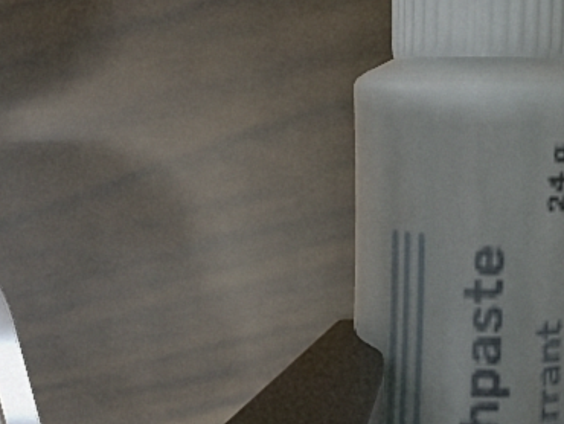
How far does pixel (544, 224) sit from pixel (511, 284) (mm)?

Between pixel (511, 284) and pixel (544, 224), the distance is 5 mm.

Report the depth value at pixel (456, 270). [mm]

The distance between the lens and pixel (456, 270) is 93 mm.

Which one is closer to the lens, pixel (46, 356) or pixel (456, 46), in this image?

For pixel (46, 356) versus pixel (456, 46), closer to the camera is pixel (456, 46).

